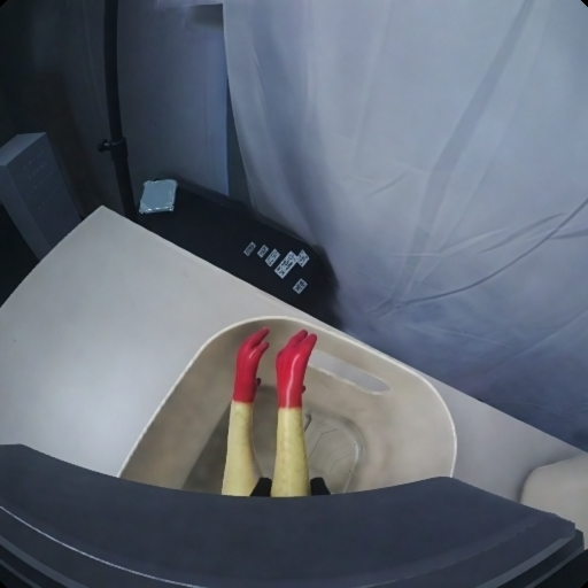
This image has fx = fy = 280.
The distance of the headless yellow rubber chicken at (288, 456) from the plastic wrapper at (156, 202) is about 62.5 centimeters.
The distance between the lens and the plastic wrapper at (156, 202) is 57.4 centimeters.
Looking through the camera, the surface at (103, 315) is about 30.5 centimeters away.
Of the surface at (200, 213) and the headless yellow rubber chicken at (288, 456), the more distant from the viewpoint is the surface at (200, 213).
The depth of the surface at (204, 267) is 36.8 centimeters.
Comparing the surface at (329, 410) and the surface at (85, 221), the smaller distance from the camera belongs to the surface at (329, 410).
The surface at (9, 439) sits 18.6 centimeters from the camera.
